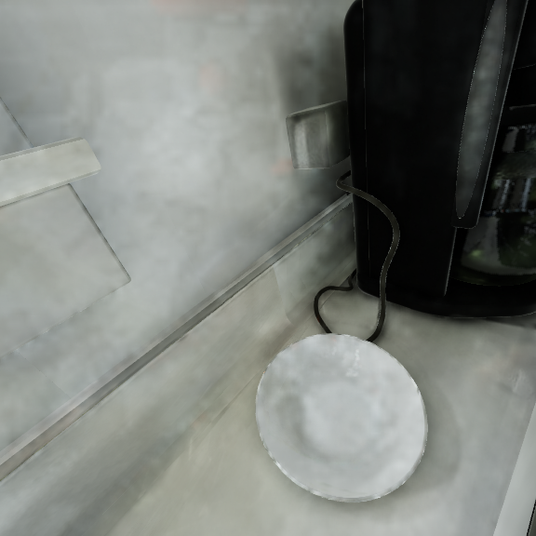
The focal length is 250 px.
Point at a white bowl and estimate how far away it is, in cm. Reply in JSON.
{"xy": [354, 388], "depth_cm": 24.6}
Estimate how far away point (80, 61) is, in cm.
15.5
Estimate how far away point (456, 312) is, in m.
0.28
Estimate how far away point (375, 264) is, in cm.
32.4
